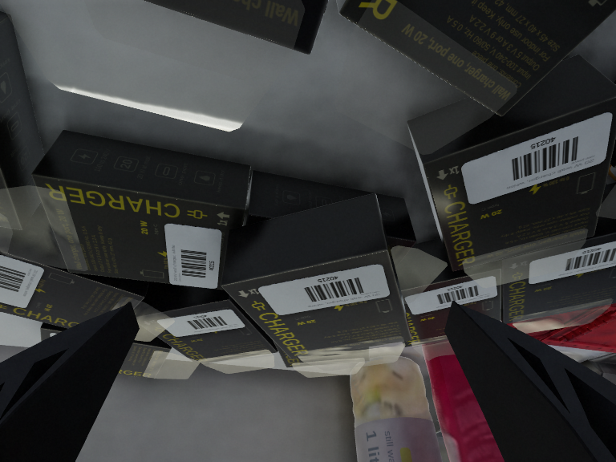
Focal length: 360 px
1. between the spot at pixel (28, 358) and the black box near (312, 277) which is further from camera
The black box near (312, 277).
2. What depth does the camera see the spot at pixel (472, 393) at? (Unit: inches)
Roughly 11.0 in.
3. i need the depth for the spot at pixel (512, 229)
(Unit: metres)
Roughly 0.188 m.
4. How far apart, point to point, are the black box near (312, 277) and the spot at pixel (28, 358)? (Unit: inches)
Roughly 3.9 in.
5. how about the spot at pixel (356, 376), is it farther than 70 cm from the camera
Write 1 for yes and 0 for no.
0
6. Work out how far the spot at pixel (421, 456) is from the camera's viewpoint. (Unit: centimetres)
Roughly 32.4 cm.
